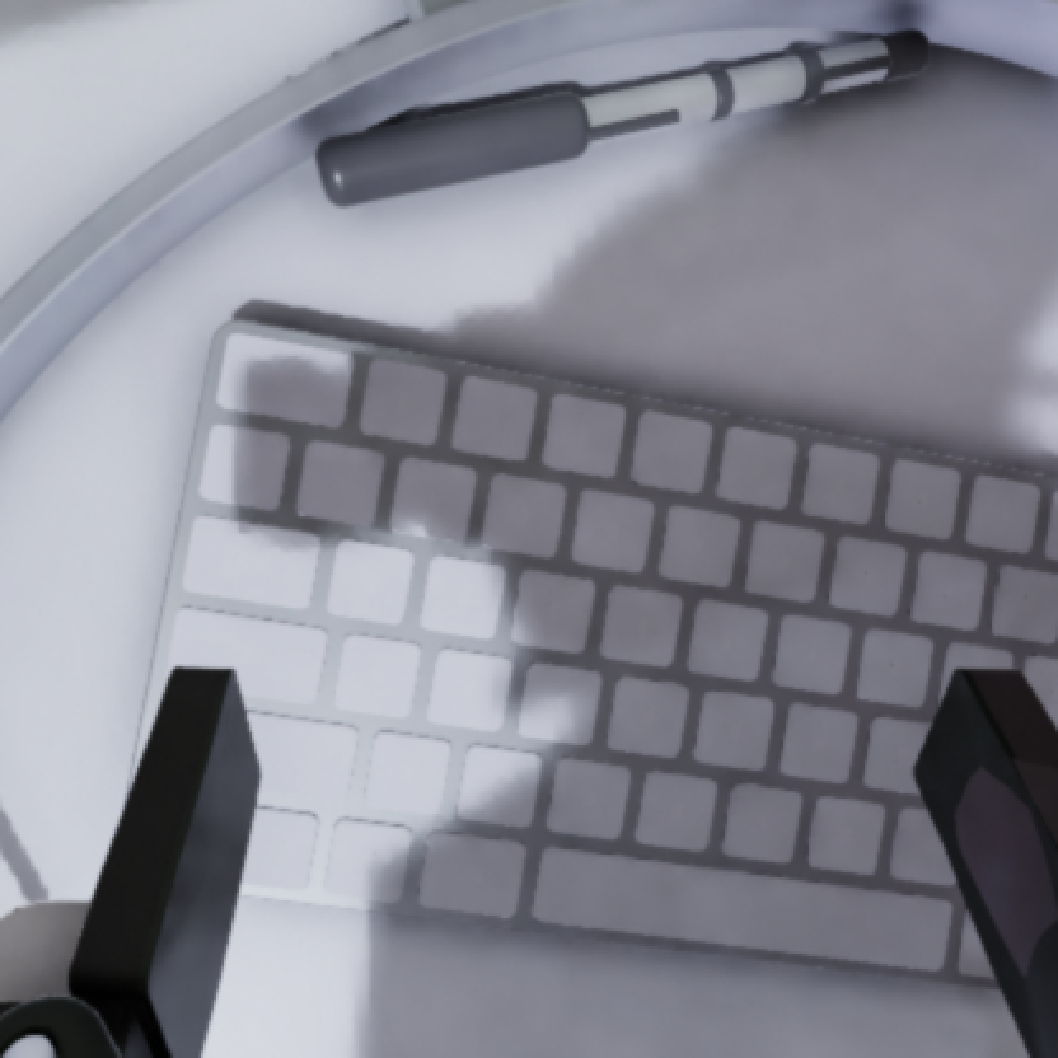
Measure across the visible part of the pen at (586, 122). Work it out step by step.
Real size ≈ 13.9 cm
Edge pixels: (318, 176), (930, 54)
Size in pixels = √((930 - 318)² + (176 - 54)²) = 624 px
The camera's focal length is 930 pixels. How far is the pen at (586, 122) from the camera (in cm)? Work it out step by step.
Depth = focal length · real size / size in pixels = 930 · 13.9 / 624 = 20.7 cm
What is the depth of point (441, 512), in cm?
19.0
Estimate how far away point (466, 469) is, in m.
0.191
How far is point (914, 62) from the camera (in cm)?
20.9
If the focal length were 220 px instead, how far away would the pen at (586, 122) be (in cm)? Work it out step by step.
Depth = focal length · real size / size in pixels = 220 · 13.9 / 624 = 4.9 cm
